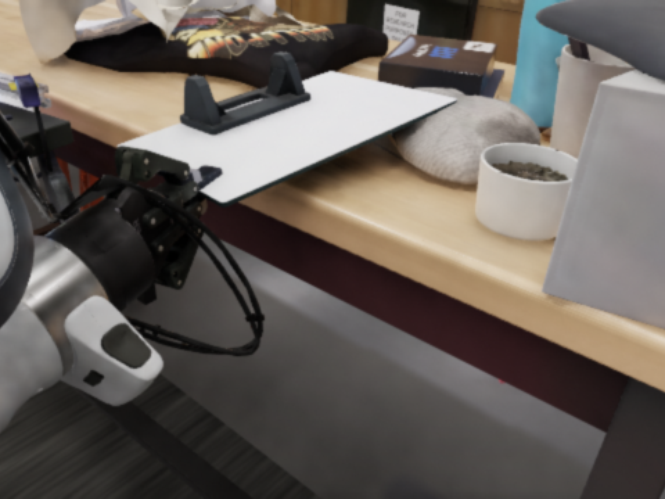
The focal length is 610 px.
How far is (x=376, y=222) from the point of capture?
53.2cm

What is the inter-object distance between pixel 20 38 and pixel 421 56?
702 millimetres

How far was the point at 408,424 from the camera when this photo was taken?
1.664 meters

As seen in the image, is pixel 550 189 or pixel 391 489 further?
pixel 391 489

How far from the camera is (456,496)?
1.481 metres

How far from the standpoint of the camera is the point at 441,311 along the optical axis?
1.780ft

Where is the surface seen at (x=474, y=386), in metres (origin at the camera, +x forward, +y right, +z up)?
(1.807, 0.418, -0.402)

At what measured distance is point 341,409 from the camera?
1695 mm

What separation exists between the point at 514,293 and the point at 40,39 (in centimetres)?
76.9

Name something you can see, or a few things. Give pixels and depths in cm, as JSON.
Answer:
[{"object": "flat white board", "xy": [245, 165], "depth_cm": 54.7}]

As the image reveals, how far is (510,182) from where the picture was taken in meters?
0.489

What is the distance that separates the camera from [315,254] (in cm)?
61.6

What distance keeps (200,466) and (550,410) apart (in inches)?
42.40

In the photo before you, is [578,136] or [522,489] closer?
[578,136]

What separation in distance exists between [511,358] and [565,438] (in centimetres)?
130.7

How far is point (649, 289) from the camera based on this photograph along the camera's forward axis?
413 mm

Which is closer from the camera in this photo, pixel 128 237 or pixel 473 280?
pixel 128 237

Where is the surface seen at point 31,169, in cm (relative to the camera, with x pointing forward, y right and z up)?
(29.5, -14.8, 3.9)
